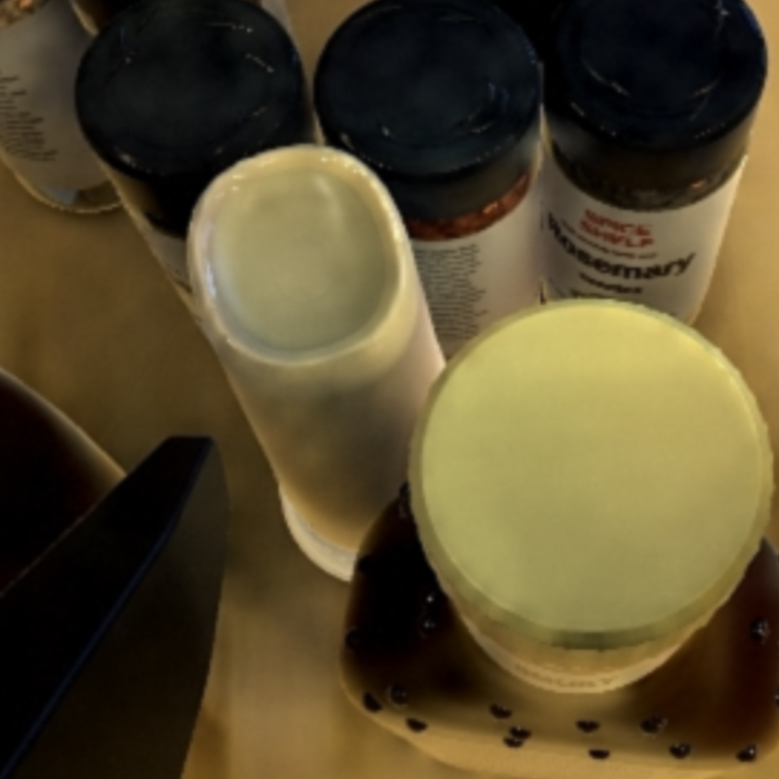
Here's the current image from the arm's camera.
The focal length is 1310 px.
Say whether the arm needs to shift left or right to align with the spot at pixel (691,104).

Right, as far as I can tell.

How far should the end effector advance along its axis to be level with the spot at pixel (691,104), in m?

0.141m more.

